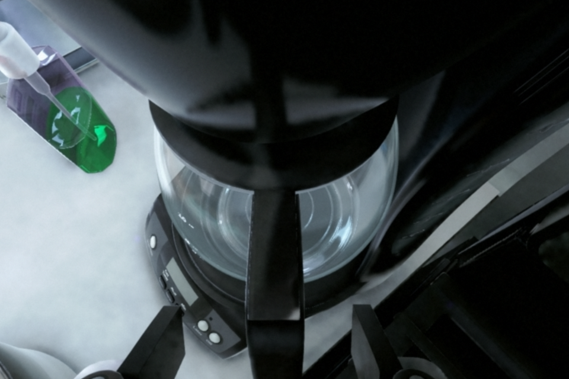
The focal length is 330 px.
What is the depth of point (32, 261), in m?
0.309
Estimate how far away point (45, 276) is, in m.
0.304
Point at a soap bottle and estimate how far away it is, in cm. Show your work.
Position in the image: (58, 100)
Opposite edges: (28, 76), (114, 154)
Apparent span = sqrt((114 - 28)^2 + (154 - 76)^2) = 116 px
True span: about 10.1 cm
Distance from the camera = focal length * true span / apparent span = 330 * 10.1 / 116 = 28.7 cm
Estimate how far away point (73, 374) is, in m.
0.257
